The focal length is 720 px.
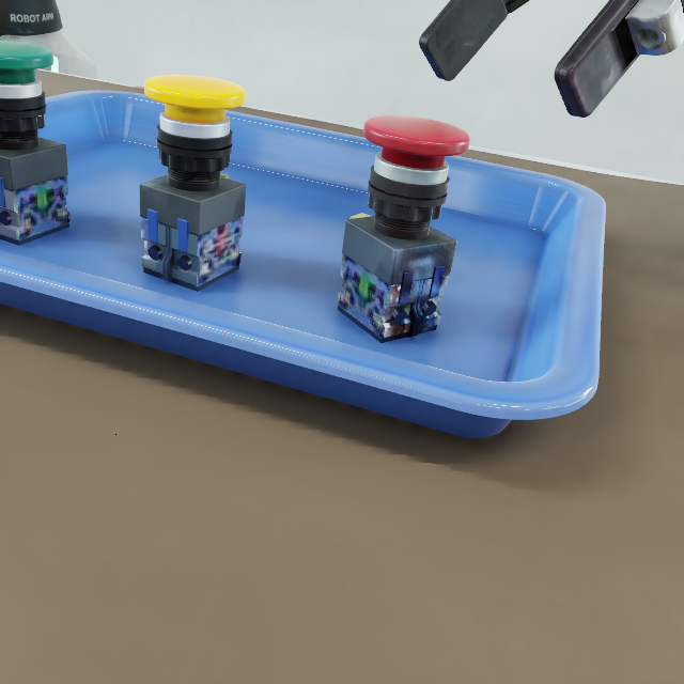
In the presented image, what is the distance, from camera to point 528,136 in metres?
1.136

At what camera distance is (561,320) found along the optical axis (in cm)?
25.0

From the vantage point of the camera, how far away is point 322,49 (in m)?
1.154

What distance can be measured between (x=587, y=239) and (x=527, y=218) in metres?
0.091

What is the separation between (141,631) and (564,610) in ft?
0.324

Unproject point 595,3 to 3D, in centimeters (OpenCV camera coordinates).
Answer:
(36.2, -48.2, 103.3)

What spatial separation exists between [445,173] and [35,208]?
179 mm

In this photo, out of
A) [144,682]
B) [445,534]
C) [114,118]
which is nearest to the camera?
[144,682]

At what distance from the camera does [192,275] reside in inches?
11.43

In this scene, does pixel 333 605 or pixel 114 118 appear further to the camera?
pixel 114 118

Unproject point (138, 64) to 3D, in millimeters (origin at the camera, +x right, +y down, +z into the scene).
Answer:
(-348, -474, 1239)

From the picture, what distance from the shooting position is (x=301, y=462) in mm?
212

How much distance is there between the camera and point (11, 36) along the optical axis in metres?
0.750

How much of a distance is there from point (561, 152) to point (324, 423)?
3.354 ft

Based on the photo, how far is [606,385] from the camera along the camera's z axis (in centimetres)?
27.3

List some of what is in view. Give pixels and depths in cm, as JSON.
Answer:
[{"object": "red button", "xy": [415, 177], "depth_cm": 25.0}, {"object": "yellow button", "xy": [197, 233], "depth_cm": 28.1}]

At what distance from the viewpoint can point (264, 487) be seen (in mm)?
200

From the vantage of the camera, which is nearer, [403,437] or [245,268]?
[403,437]
